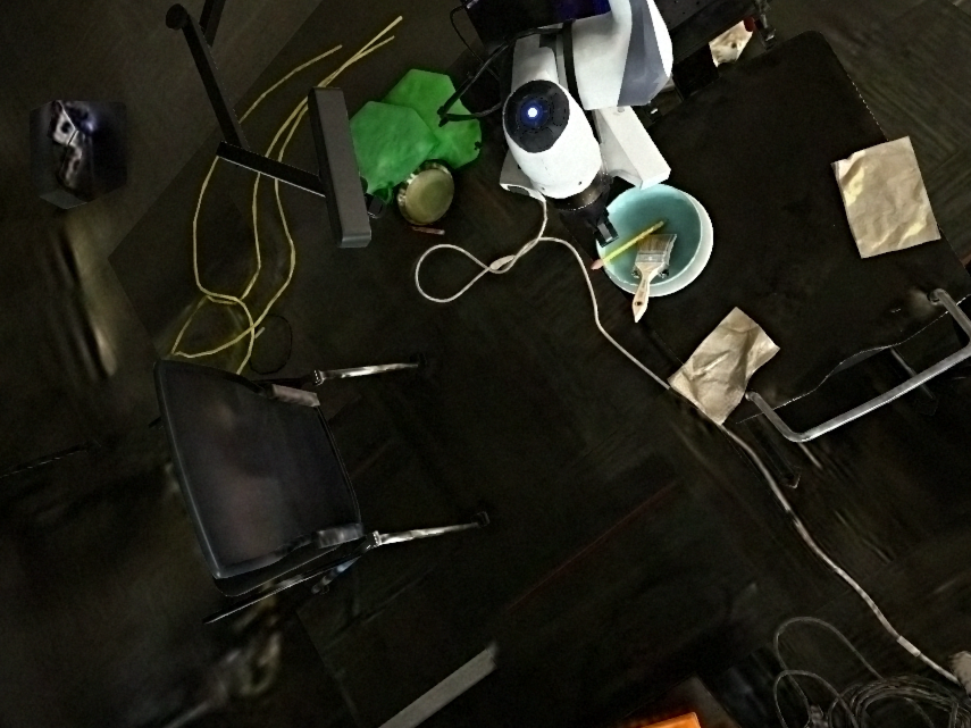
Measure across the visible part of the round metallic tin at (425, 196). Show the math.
True size ≈ 20.3 cm
Edges: (403, 216), (451, 173)
Size in pixels = √((451 - 403)² + (216 - 173)²) = 64 px
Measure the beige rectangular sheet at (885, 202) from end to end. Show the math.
True size ≈ 16.5 cm
Edges: (868, 147), (900, 249)
Size in pixels = √((900 - 868)² + (249 - 147)²) = 107 px
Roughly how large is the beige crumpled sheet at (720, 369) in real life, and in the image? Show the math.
True size ≈ 15.8 cm
Edges: (693, 403), (758, 324)
Size in pixels = √((758 - 693)² + (403 - 324)²) = 102 px
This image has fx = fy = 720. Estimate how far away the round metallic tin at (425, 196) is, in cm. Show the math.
Distance = focal length · true size / size in pixels = 720 · 20.3 / 64 = 228.4 cm
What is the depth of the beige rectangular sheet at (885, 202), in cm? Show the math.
Distance = focal length · true size / size in pixels = 720 · 16.5 / 107 = 111.0 cm
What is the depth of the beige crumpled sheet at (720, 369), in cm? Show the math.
Distance = focal length · true size / size in pixels = 720 · 15.8 / 102 = 111.5 cm
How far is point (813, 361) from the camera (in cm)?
110.1
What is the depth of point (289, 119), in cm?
255.7
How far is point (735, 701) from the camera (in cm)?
172.0
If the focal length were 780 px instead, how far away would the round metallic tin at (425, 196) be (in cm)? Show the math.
Distance = focal length · true size / size in pixels = 780 · 20.3 / 64 = 247.4 cm
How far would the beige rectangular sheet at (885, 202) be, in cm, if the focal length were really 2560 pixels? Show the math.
Distance = focal length · true size / size in pixels = 2560 · 16.5 / 107 = 394.8 cm
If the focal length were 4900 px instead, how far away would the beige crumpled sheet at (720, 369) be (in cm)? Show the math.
Distance = focal length · true size / size in pixels = 4900 · 15.8 / 102 = 759.0 cm
